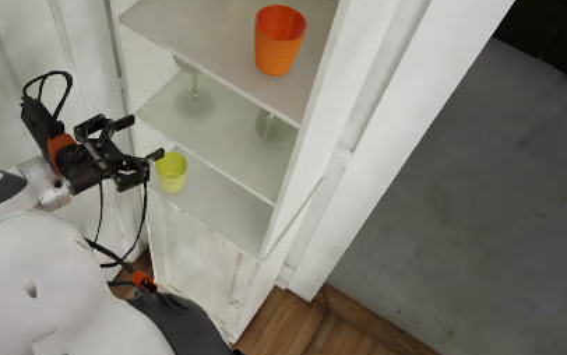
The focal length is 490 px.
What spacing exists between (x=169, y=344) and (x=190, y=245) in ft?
3.381

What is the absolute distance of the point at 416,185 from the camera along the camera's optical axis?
238.6 cm

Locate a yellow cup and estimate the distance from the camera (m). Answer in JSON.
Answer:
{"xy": [173, 169], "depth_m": 1.201}

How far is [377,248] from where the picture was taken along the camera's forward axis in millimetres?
2166

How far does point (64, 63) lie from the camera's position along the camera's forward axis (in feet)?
3.289

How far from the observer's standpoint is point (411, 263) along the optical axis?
7.071 ft

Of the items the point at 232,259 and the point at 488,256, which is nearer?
the point at 232,259

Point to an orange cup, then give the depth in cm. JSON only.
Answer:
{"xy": [285, 30], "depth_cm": 75.7}

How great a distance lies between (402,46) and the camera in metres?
0.926

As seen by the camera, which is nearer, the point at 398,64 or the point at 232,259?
the point at 398,64

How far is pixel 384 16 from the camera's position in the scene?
77.9 centimetres

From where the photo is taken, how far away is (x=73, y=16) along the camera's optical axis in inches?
36.72

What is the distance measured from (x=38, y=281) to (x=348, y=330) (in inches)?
68.94

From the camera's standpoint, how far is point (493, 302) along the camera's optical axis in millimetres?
2126

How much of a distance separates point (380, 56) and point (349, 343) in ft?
4.292

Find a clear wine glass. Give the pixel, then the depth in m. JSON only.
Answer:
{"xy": [203, 105], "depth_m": 1.021}

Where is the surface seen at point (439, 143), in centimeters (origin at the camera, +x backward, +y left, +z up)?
(-255.2, -80.4, 17.6)

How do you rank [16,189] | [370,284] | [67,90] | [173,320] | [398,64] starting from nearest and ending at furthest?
[173,320] < [16,189] < [67,90] < [398,64] < [370,284]

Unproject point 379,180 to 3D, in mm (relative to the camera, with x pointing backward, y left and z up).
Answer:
(-1212, -236, -9)

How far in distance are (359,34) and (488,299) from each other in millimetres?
1799
